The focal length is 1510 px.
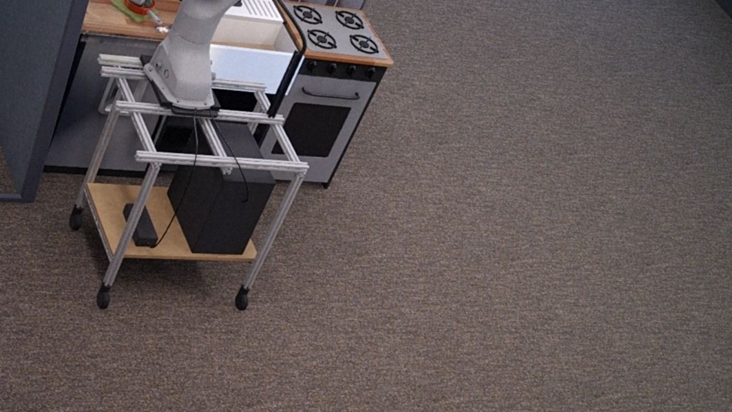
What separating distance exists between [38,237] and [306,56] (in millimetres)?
946

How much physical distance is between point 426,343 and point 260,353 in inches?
22.64

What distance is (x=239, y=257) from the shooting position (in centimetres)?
417.1

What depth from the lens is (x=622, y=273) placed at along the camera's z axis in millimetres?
5221

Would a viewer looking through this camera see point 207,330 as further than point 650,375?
No

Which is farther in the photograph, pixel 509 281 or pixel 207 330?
pixel 509 281

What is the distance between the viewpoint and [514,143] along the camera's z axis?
5.610 metres

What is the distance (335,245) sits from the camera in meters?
4.685

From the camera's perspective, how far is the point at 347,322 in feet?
14.509

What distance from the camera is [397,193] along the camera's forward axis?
16.558 ft

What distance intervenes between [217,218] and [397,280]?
833mm

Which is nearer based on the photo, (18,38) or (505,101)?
(18,38)

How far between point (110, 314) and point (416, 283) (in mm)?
1070

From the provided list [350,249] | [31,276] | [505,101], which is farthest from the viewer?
[505,101]

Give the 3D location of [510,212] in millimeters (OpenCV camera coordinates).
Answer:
(502, 23, 5235)

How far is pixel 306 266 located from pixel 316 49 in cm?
65.5

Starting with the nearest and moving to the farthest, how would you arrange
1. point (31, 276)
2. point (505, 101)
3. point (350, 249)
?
point (31, 276) < point (350, 249) < point (505, 101)

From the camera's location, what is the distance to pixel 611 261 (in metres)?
5.254

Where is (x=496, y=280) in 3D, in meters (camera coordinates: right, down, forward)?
(0.424, 0.242, 4.887)

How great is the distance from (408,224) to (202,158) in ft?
4.058

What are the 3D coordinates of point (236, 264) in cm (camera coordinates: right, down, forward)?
(-38.0, 17.3, 442.0)

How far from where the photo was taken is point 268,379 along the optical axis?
4098 millimetres

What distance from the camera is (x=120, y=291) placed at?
13.551 feet
